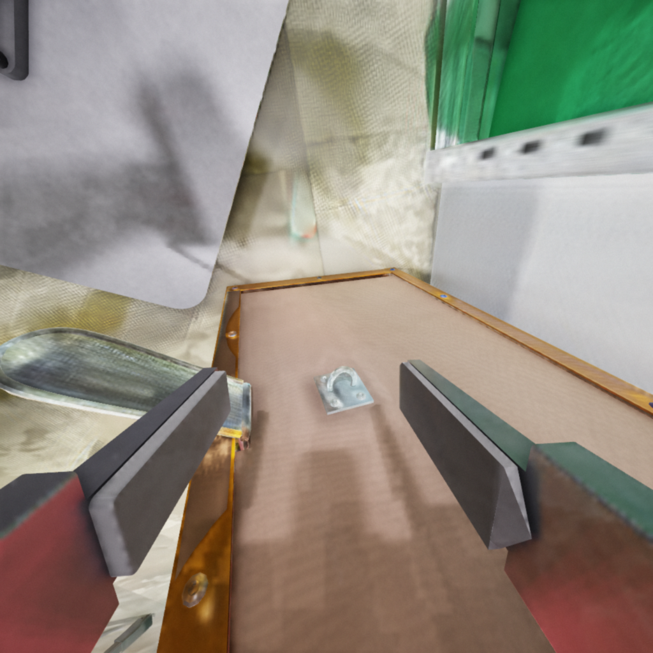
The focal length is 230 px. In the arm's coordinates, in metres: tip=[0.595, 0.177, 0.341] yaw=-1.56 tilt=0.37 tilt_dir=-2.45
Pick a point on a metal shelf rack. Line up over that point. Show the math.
Metal shelf rack: at (558, 157)
Going straight down, the gripper lands at: (262, 243)
Offset right in the picture ≈ 0.218 m
Offset up in the picture ≈ 0.077 m
Picture right, in the arm's axes = (cos(yaw), sin(yaw)) = (cos(-1.56), sin(-1.56)) = (0.011, -1.000)
Picture up, in the arm's axes = (-sin(yaw), cos(yaw)) = (1.000, 0.011)
Move = offset right × picture right + offset up × picture up = 0.218 × (0.011, -1.000) + 0.077 × (1.000, 0.011) = (0.079, -0.217) m
Target = tip + move = (0.595, 0.177) + (0.079, -0.217) = (0.674, -0.040) m
Distance to move = √(0.079² + (-0.217)²) = 0.231 m
Already lined up (within 0.02 m)? 0.231 ≥ 0.02, so no
